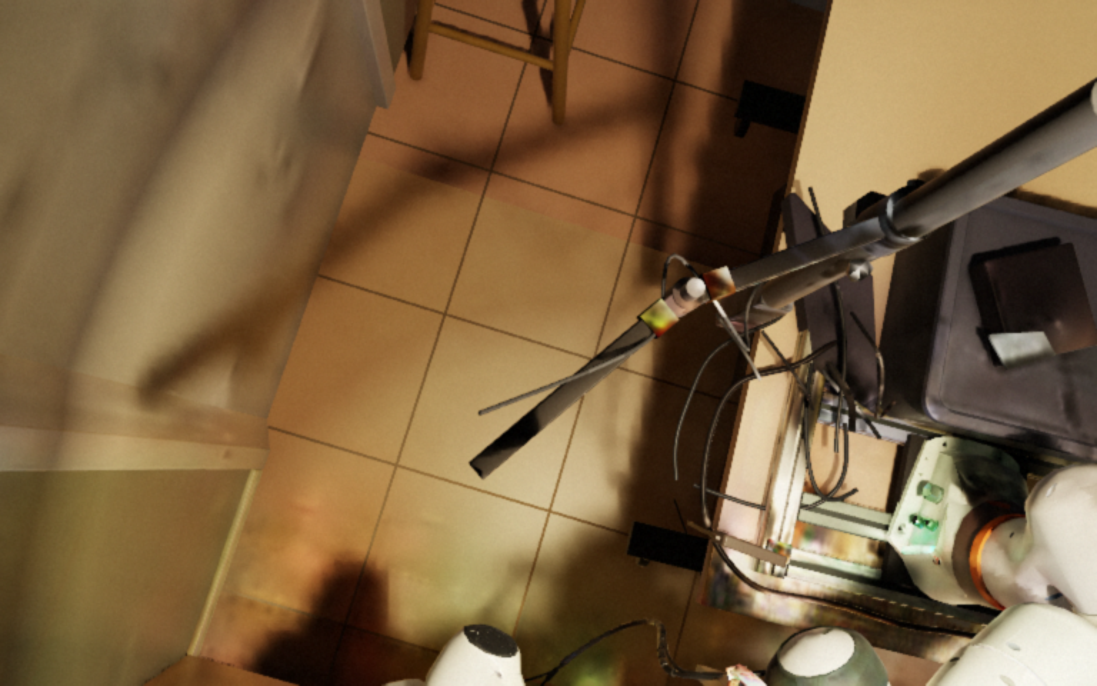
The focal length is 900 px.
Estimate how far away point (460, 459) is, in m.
1.993
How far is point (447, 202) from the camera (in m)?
2.072
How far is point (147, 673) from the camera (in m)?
1.606
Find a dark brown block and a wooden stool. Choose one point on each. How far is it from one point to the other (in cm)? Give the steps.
Dark brown block: at (1013, 290), depth: about 106.4 cm
Wooden stool: at (559, 77), depth: about 191.7 cm
Offset in the image plane: about 73.1 cm
Depth offset = 191.7 - 106.4 = 85.3 cm
Total distance = sqrt(offset in the image plane^2 + depth offset^2) = sqrt(73.1^2 + 85.3^2) = 112.3 cm
